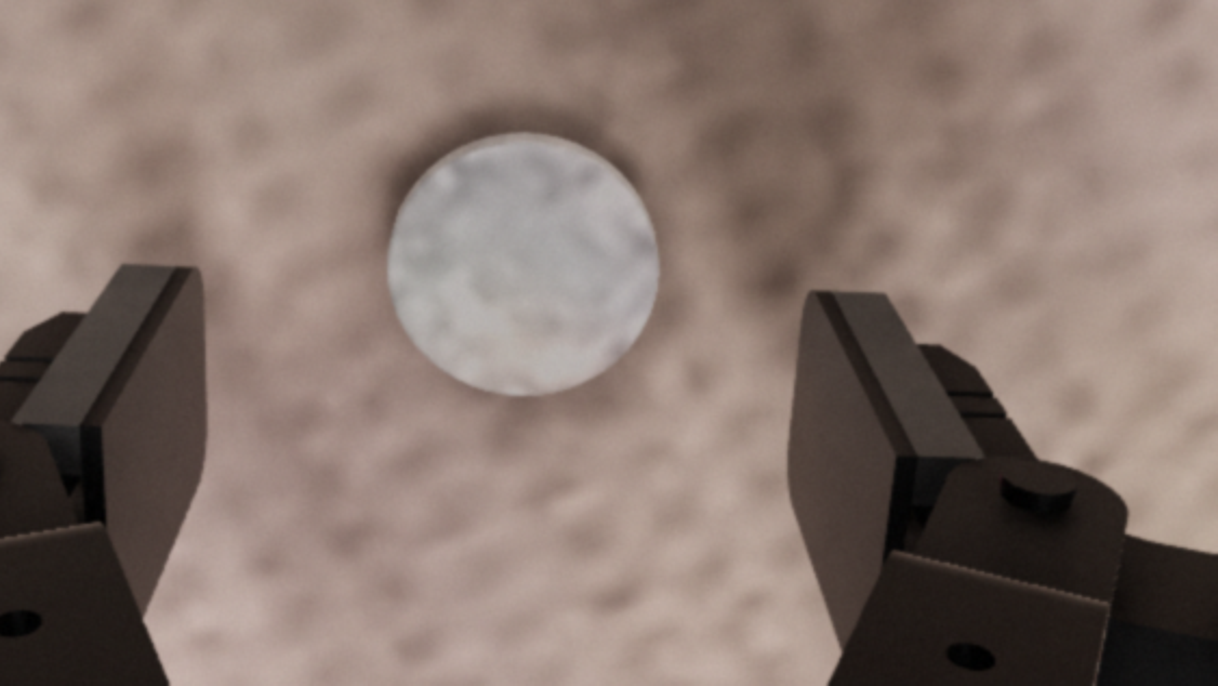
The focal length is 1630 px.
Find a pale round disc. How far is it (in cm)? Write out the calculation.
Pixel: (544, 299)
Opposite edges: (387, 264), (659, 264)
Span in the image = 659 - 387 = 272 px
Real span ~ 2.8 cm
Depth = focal length * real span / span in the image = 1630 * 2.8 / 272 = 16.8 cm
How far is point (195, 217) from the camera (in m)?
0.17
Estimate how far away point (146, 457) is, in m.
0.13
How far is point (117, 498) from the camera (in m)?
0.12
